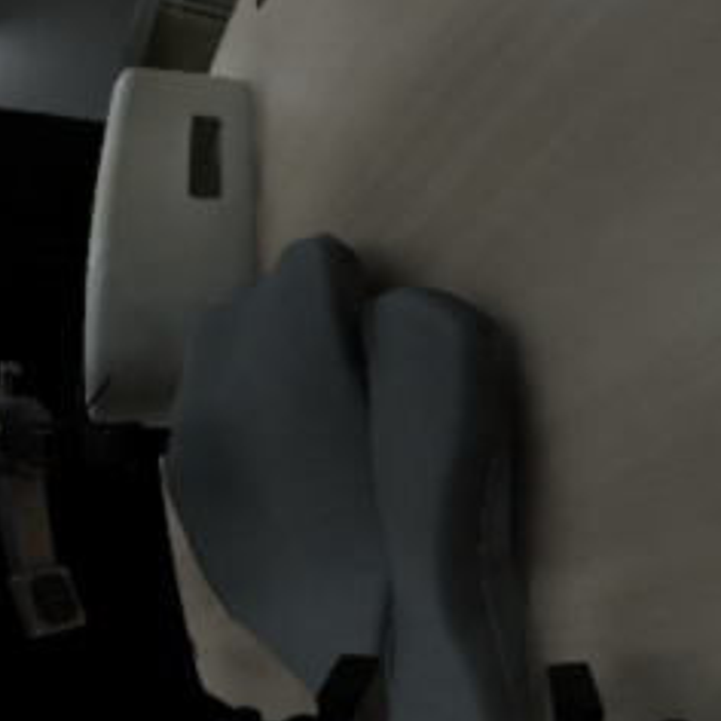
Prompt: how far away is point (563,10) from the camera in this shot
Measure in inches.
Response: I'd say 4.6 inches.

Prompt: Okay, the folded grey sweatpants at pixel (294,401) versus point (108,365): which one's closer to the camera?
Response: The folded grey sweatpants at pixel (294,401), I think.

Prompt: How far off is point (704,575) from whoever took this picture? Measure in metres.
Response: It's roughly 0.089 metres from the lens.

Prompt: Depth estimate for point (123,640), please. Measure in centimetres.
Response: I'd estimate 145.7 centimetres.

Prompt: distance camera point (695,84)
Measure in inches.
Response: Its depth is about 3.4 inches.

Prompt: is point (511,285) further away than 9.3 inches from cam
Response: No

